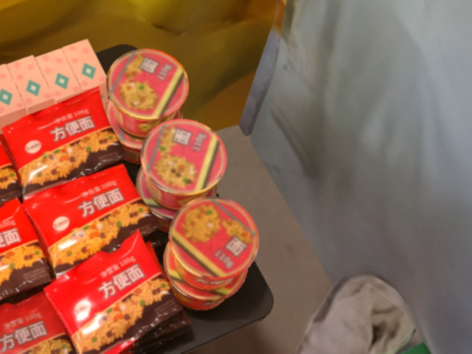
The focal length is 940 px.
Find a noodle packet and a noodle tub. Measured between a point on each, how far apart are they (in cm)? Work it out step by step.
Noodle packet: pixel (95, 310), depth ≈ 142.9 cm
Noodle tub: pixel (200, 240), depth ≈ 142.6 cm
Difference across the image ≈ 19.2 cm
Depth difference = 142.9 - 142.6 = 0.3 cm
Total distance = sqrt(difference across the image^2 + depth difference^2) = sqrt(19.2^2 + 0.3^2) = 19.2 cm
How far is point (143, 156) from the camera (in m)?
1.49
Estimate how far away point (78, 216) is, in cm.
150.0
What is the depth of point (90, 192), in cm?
152.1
